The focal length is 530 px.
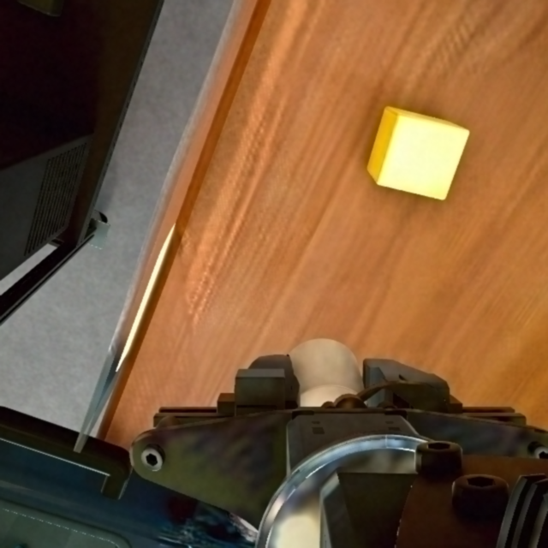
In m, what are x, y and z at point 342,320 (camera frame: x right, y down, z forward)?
(0.035, 0.024, 0.276)

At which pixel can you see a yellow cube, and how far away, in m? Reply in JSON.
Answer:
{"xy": [408, 156], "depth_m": 0.213}

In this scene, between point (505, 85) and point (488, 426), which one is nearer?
point (488, 426)

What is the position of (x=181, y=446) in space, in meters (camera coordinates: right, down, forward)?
(-0.022, 0.041, 0.126)

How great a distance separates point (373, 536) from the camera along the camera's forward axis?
6.2 cm

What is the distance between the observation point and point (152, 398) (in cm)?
29.8

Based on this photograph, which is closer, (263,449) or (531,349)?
(263,449)

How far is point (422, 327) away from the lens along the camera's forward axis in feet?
0.907

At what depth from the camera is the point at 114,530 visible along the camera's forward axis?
0.279m

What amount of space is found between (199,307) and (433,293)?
11.9cm

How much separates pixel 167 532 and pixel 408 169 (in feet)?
0.724

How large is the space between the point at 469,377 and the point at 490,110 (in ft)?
0.455

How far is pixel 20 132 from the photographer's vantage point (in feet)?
2.001

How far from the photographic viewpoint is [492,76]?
0.752 ft

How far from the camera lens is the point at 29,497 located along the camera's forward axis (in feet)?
0.892

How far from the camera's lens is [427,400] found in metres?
0.134

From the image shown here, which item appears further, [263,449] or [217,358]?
[217,358]

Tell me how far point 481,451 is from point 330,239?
0.483 ft
